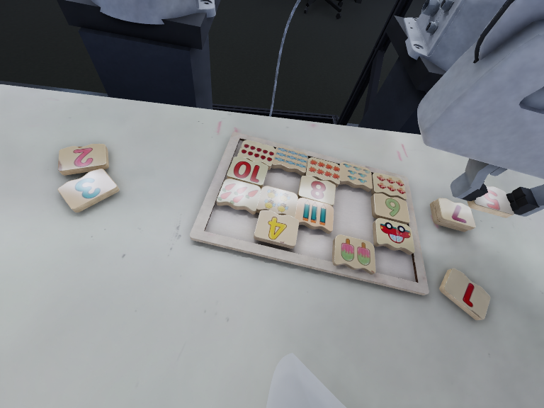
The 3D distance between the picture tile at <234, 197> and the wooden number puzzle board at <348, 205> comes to 11 centimetres.
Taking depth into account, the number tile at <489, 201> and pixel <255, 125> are 24 centimetres apart.
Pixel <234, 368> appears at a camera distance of 15 centimetres.
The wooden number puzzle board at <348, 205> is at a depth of 23 centimetres.
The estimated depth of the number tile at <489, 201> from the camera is 20 centimetres.
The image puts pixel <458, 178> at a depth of 20 centimetres.
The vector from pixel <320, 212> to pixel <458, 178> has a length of 12 centimetres.
